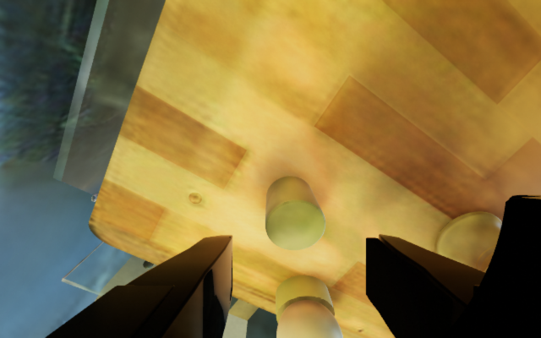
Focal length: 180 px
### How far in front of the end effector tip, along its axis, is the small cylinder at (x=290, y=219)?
0.9 cm

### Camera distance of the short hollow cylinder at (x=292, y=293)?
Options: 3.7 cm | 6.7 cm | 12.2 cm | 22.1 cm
12.2 cm

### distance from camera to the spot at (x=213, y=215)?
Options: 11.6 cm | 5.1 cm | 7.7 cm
11.6 cm

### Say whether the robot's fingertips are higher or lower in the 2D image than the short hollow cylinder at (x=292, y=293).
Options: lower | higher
higher

